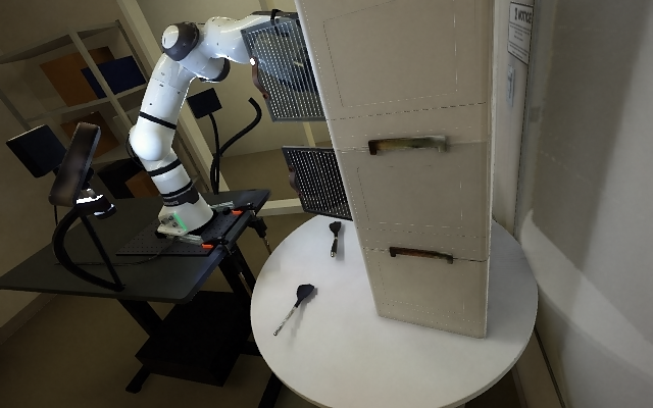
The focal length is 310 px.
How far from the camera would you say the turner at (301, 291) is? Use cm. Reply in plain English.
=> 104.3 centimetres or so.
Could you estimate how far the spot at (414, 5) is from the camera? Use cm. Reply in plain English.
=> The camera is 42.9 centimetres from the spot at (414, 5).
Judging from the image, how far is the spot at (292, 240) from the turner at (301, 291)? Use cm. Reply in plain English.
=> 31.7 centimetres or so.
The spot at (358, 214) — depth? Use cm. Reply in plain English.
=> That's 70.0 centimetres.
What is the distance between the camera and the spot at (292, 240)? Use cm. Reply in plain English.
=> About 132.1 centimetres.
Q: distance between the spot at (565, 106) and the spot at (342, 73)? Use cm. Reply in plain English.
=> Somewhere around 44.2 centimetres.
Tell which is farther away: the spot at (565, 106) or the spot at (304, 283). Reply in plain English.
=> The farther one is the spot at (304, 283).
